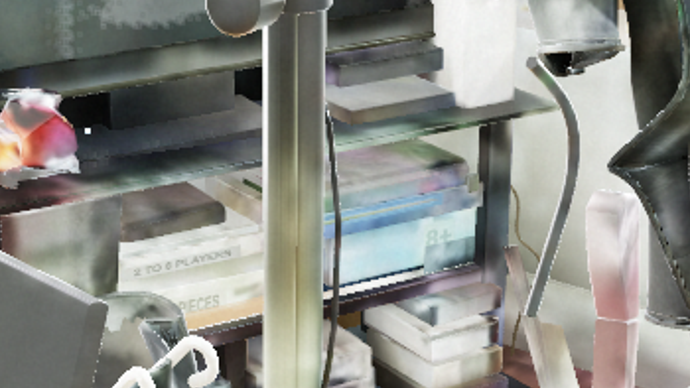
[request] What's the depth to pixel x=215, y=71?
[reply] Its depth is about 263 cm.
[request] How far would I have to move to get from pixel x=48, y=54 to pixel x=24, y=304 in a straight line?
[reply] Just about 194 cm.
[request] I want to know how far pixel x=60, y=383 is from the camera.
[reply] I'd estimate 59 cm.
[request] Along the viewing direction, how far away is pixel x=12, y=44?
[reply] 247 cm, roughly.
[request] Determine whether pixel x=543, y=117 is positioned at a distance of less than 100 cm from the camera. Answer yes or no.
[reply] No
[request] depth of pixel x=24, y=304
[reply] 60 cm, roughly.
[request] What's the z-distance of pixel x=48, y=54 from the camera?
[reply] About 250 cm from the camera.
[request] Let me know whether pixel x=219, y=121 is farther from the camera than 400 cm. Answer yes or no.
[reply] No
